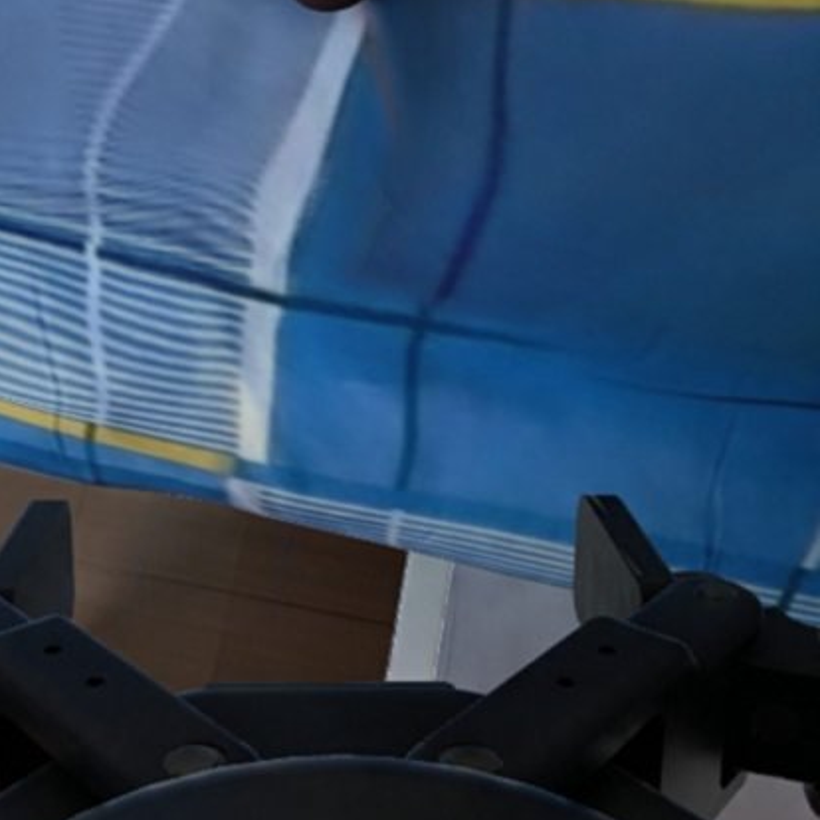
Input: How far to go forward till I'm level with the surface at <157, 171> (centimetres)? A rough figure will do. Just the number.
Output: 10
Input: How far to go forward till I'm level with the surface at <797, 115> (centimetres)? A rough figure will do. Just the number.
Output: 8
Input: How far to go forward till I'm level with the surface at <450, 80> (centimetres)? A rough figure will do. Just the number.
Output: 10
